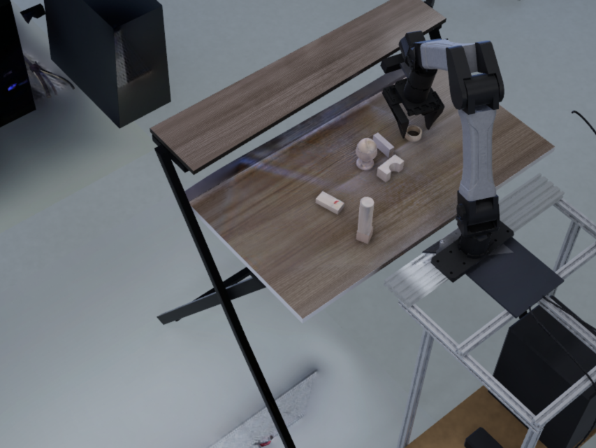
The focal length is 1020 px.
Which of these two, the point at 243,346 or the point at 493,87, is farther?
the point at 243,346

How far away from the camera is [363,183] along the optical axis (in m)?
2.367

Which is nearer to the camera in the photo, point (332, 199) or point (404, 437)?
point (332, 199)

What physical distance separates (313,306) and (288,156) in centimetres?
43.5

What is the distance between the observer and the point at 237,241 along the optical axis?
2248 mm

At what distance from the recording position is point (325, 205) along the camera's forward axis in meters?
2.306

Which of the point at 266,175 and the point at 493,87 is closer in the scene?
the point at 493,87

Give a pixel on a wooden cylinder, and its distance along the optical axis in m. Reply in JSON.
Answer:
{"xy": [363, 213], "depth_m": 2.178}

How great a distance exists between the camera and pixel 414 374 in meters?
2.295

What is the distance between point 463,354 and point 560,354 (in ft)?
1.313

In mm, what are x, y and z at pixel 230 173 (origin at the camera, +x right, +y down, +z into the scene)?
(-157, -118, 2371)

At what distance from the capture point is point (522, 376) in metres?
2.479

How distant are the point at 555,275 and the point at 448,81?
642 mm

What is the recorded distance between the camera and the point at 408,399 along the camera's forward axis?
7.824 ft

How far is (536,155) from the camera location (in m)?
2.440

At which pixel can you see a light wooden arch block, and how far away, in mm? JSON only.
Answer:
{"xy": [387, 169], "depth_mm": 2357}

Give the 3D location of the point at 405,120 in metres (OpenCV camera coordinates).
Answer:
(0.251, -0.241, 2.374)

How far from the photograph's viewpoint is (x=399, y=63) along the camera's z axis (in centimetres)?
238.2

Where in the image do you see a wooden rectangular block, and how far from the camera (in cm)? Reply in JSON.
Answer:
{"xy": [328, 203], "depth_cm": 230.5}

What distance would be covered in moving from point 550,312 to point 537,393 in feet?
1.156
